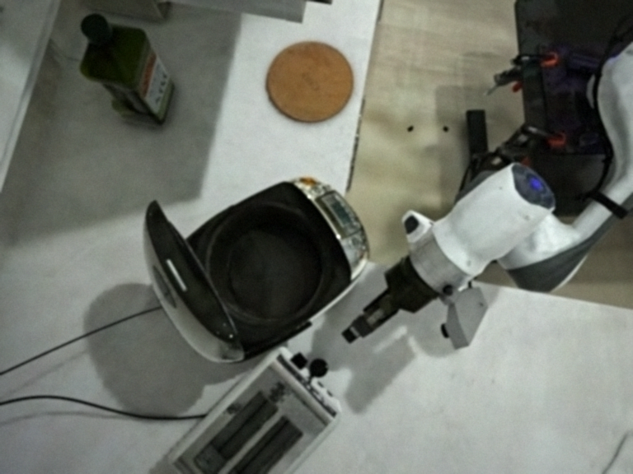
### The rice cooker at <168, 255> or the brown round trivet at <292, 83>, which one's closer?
the rice cooker

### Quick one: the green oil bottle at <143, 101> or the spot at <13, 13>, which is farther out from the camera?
the green oil bottle at <143, 101>

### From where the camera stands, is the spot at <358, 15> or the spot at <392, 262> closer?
the spot at <358, 15>

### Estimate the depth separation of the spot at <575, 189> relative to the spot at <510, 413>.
11.0 inches

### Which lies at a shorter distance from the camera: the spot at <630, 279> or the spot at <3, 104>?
the spot at <3, 104>

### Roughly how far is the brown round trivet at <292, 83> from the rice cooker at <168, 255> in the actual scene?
23.5 inches

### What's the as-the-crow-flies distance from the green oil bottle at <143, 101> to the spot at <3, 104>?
19.0 inches

